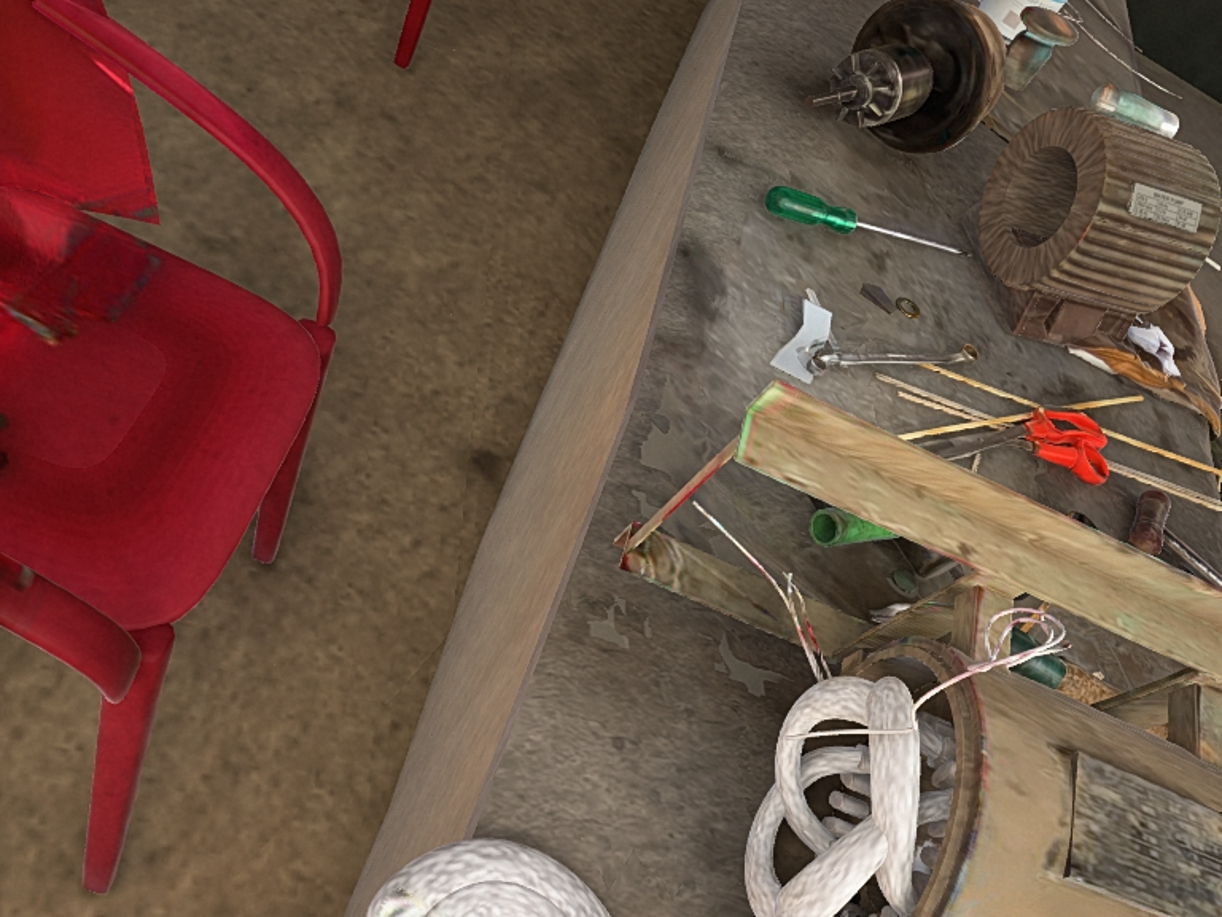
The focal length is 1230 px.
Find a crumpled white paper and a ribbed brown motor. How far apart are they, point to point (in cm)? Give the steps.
Crumpled white paper: at (1152, 339), depth: about 130.2 cm
Ribbed brown motor: at (1095, 261), depth: about 120.6 cm
Gap across the image: about 11.9 cm
Depth gap = 130.2 - 120.6 = 9.6 cm
Straight-line distance = sqrt(gap across the image^2 + depth gap^2) = sqrt(11.9^2 + 9.6^2) = 15.3 cm
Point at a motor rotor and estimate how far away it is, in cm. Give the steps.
Position in the image: (902, 59)
Opposite edges: (884, 4), (984, 116)
Span in pixels = sqrt((984 - 884)^2 + (116 - 4)^2) = 150 px
Physical span: about 16.7 cm
Distance = focal length * physical span / span in pixels = 1230 * 16.7 / 150 = 136.9 cm
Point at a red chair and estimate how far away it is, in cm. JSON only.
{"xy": [104, 476], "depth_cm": 108.5}
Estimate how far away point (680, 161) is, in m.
1.690
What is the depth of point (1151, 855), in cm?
58.4
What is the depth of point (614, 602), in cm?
81.0
